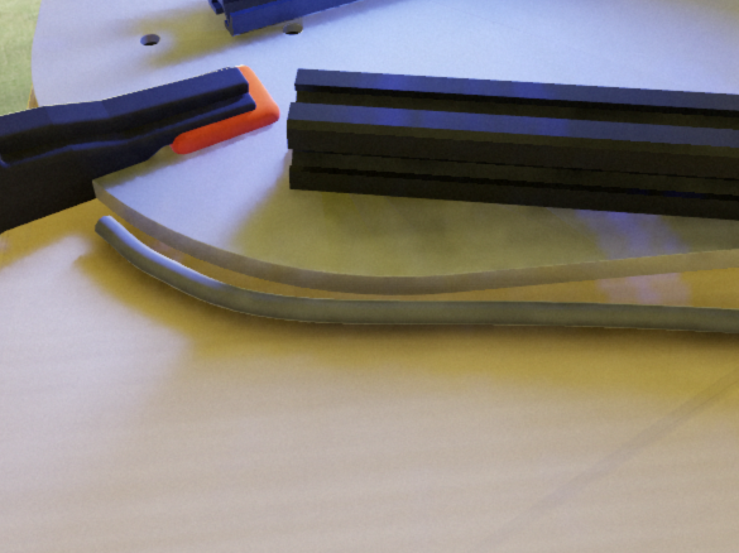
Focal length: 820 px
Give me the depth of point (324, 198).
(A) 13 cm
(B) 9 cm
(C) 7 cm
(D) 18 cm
D

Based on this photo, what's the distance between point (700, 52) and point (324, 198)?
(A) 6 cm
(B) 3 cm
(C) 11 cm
C

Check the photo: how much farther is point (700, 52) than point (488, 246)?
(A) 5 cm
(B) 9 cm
A

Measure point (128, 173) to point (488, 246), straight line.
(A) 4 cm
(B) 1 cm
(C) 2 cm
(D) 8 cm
D

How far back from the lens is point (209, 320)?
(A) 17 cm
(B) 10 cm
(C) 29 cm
A

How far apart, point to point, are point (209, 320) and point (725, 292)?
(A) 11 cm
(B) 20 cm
A

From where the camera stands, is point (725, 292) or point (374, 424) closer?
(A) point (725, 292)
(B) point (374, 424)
B

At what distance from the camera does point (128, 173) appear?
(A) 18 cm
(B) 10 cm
A

